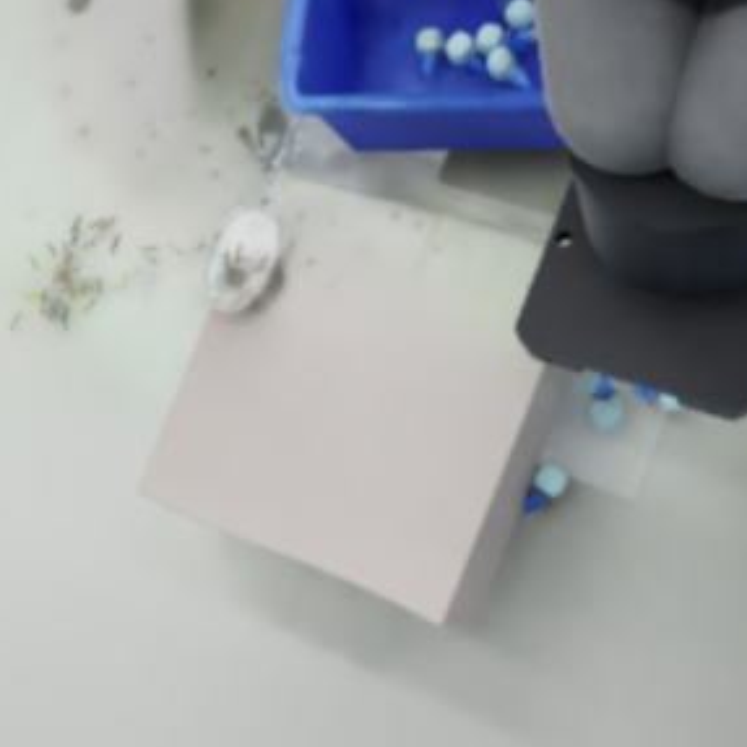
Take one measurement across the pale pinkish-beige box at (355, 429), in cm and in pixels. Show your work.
Actual size ~ 14.9 cm
Opposite edges: (303, 562), (443, 211)
Size in pixels = sqrt((443 - 303)**2 + (562 - 211)**2) = 378 px
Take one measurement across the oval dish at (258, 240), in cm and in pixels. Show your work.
Actual size ~ 4.5 cm
Opposite edges: (223, 309), (258, 206)
Size in pixels = sqrt((258 - 223)**2 + (309 - 206)**2) = 109 px
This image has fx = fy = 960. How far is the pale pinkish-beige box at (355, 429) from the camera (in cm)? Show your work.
Depth = focal length * actual size / size in pixels = 960 * 14.9 / 378 = 37.8 cm
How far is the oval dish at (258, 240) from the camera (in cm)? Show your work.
Depth = focal length * actual size / size in pixels = 960 * 4.5 / 109 = 39.6 cm
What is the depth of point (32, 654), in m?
0.474
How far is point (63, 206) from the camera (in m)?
0.502
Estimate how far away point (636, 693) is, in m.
0.390
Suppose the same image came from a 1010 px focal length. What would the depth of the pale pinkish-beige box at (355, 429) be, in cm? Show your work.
Depth = focal length * actual size / size in pixels = 1010 * 14.9 / 378 = 39.8 cm
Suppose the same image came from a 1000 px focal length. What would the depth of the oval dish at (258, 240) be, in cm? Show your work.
Depth = focal length * actual size / size in pixels = 1000 * 4.5 / 109 = 41.3 cm
